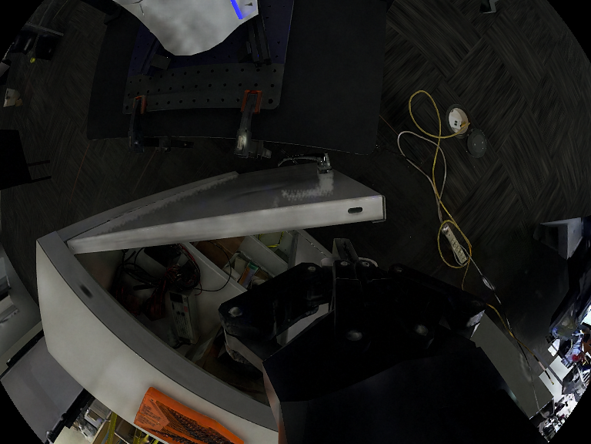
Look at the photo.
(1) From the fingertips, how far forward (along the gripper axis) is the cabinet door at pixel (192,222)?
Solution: 3.9 cm
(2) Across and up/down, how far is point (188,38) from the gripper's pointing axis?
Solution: left 17.6 cm and up 23.4 cm
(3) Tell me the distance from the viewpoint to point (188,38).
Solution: 21.6 cm
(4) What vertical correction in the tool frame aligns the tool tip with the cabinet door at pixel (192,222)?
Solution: up 0.8 cm
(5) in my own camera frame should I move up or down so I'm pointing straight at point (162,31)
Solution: up
